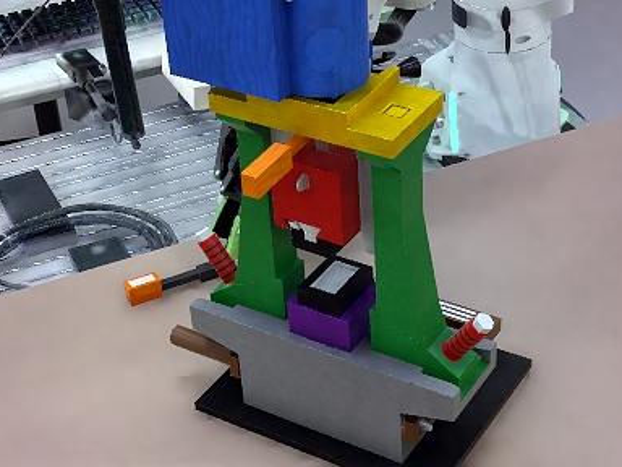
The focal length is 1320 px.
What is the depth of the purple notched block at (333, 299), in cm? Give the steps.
Real span ≈ 6.5 cm
Opposite edges: (319, 343), (347, 259)
Span in the image = √((347 − 319)² + (343 − 259)²) = 89 px
Depth = focal length × real span / span in the image = 1320 × 6.5 / 89 = 96.4 cm
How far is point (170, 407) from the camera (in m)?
1.043
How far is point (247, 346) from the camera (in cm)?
99.0
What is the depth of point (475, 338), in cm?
89.5
